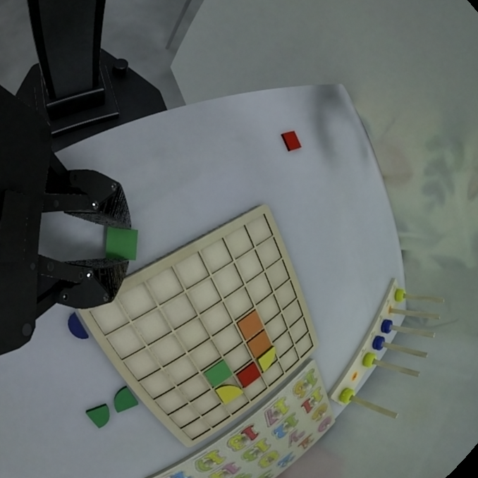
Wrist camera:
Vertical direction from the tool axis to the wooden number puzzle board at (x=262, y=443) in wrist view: down
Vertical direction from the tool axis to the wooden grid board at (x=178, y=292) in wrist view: down
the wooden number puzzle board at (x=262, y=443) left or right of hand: right
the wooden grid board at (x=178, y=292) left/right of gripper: right
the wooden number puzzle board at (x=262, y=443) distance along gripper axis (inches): 3.4
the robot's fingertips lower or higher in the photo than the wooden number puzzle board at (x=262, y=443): higher
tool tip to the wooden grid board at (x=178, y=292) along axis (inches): 1.4
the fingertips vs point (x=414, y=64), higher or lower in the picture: lower
